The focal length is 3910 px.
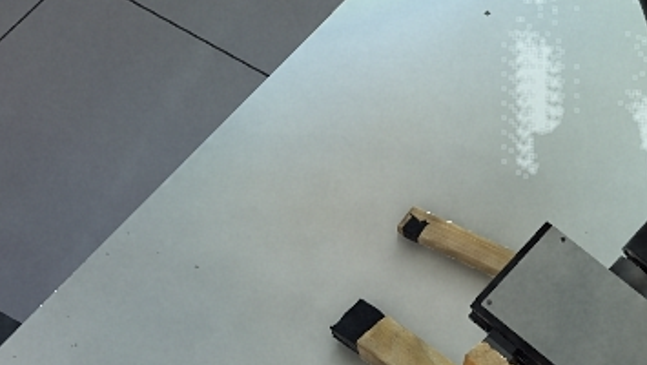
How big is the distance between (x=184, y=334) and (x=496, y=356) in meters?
0.406

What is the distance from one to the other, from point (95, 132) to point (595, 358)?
1.469 m

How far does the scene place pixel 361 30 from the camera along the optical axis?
3.185 m

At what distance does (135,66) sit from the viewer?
417.4 cm

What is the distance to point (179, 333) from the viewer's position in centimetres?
300.0

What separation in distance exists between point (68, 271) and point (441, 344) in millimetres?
1087

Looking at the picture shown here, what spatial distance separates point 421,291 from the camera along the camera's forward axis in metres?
3.008

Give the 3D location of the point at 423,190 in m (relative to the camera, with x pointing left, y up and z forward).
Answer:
(-0.079, -0.006, 3.072)

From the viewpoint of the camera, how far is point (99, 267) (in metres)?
3.048

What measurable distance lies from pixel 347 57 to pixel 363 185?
0.136 metres

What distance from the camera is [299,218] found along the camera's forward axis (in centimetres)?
306.4

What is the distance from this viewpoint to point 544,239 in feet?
9.082

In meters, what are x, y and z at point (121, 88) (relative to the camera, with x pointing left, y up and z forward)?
(0.215, 0.100, 4.156)

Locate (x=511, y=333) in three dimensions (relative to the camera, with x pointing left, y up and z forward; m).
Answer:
(-0.132, -0.106, 2.746)

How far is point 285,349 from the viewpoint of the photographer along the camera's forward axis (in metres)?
2.982

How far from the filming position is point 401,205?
3064 millimetres
